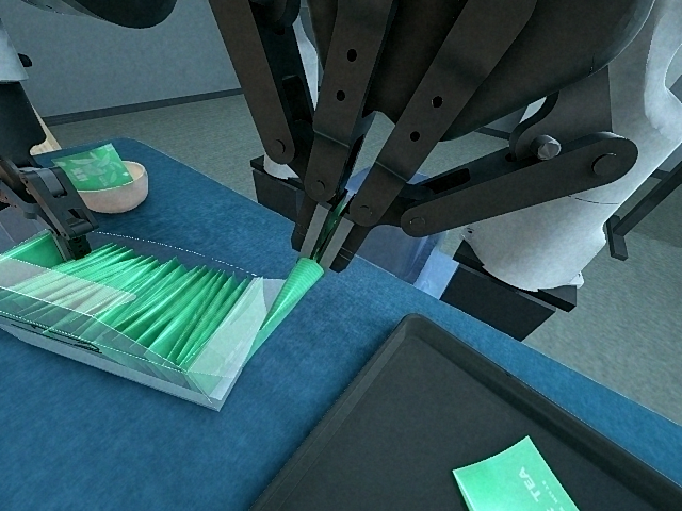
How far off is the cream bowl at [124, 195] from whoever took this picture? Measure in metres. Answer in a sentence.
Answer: From the lens, the cream bowl at [124, 195] is about 0.424 m away.
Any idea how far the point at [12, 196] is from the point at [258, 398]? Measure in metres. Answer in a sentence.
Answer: The point at [12, 196] and the point at [258, 398] sit about 0.282 m from each other.
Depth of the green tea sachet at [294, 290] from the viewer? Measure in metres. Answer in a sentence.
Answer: The distance between the lens and the green tea sachet at [294, 290] is 0.103 m.
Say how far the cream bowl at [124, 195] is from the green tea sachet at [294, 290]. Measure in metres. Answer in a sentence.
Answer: The distance of the cream bowl at [124, 195] from the green tea sachet at [294, 290] is about 0.484 m.
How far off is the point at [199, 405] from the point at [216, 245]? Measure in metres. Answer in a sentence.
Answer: The 3D distance between the point at [216, 245] and the point at [199, 405] comes to 0.237 m.
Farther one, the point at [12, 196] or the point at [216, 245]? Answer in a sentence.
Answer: For the point at [12, 196] versus the point at [216, 245], the deeper object is the point at [216, 245].
